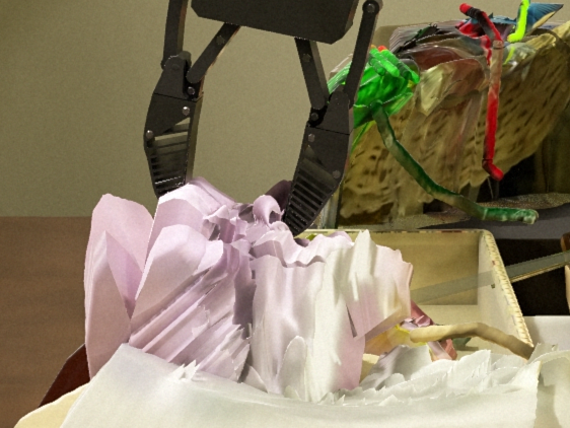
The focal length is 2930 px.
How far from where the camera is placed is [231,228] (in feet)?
4.621

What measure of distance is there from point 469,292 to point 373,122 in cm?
14.5

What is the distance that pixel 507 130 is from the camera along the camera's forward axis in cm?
228.2

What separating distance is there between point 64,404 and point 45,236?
93.4 centimetres

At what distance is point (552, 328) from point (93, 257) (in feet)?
2.599

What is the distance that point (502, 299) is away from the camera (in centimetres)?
197.4

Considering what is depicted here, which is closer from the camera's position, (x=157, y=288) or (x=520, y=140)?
(x=157, y=288)

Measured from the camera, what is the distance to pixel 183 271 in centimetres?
137.5

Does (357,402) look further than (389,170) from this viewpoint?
No

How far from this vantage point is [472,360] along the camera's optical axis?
1.414 metres

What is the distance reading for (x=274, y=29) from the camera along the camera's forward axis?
1409 mm

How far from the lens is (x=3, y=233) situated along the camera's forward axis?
2.428m

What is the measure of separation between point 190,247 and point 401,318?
0.147 meters

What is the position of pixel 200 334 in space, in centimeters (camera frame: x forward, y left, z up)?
(137.6, 4.0, -5.6)

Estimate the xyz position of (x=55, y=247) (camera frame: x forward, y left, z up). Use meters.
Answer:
(2.378, 0.186, -0.028)

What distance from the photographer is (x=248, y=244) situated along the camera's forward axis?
142.1 centimetres

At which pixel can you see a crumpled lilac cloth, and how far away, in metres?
[220,282], 1.380 metres

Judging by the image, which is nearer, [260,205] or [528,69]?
[260,205]
